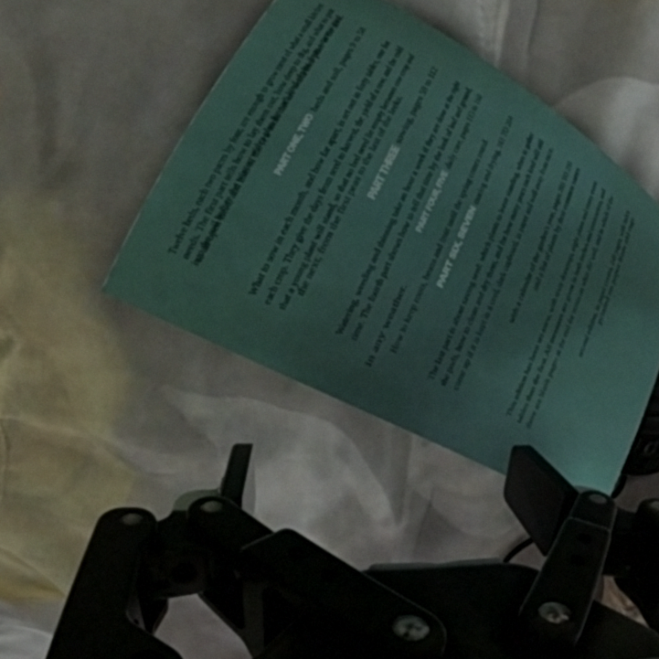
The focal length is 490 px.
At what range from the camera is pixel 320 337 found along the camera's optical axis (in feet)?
0.555

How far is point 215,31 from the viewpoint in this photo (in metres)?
0.196

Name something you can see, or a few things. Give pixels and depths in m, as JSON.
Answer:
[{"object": "teal book", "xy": [350, 187], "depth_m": 0.173}]

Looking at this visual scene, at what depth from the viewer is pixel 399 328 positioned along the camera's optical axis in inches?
6.91

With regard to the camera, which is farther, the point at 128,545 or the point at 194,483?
the point at 194,483

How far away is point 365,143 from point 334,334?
7.2 centimetres

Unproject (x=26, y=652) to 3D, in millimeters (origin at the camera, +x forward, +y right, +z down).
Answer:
(290, -257, 262)

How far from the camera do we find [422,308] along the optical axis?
0.583ft

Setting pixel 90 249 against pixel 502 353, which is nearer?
pixel 502 353

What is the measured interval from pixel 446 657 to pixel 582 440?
0.160m

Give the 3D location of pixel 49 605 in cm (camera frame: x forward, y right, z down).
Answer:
(27.7, -20.7, 19.6)

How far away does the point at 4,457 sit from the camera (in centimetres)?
23.2

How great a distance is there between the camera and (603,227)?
19.9 centimetres

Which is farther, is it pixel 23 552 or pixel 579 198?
pixel 23 552

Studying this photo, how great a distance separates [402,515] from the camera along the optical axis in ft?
0.887

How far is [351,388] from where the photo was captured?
0.171 meters

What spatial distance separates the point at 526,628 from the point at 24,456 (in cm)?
27.3

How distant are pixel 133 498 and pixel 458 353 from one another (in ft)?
0.651
